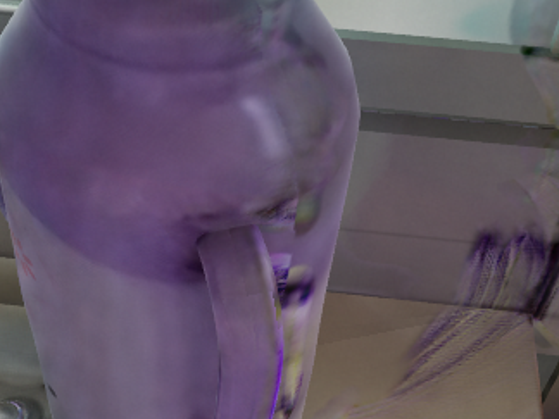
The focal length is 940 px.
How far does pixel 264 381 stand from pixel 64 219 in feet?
0.34

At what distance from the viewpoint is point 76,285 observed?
1.306 ft

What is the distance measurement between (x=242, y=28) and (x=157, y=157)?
0.182 feet

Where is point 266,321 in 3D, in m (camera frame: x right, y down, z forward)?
(-0.005, 0.043, 0.356)

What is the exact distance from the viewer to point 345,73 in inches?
15.41

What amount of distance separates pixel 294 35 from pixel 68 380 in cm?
22.0

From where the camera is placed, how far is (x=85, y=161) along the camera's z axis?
1.144 ft

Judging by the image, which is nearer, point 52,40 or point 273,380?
point 52,40

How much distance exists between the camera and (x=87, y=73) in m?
0.34

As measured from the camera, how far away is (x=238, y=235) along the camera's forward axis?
362mm

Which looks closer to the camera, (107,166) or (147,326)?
(107,166)

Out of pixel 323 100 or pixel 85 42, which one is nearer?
pixel 85 42

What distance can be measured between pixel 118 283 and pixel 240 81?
10.2 cm

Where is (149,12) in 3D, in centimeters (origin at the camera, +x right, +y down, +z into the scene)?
(-4.5, -6.8, 32.5)

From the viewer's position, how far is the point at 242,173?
35.3cm

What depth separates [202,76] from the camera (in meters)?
0.34

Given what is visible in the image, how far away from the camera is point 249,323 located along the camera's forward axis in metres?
0.35

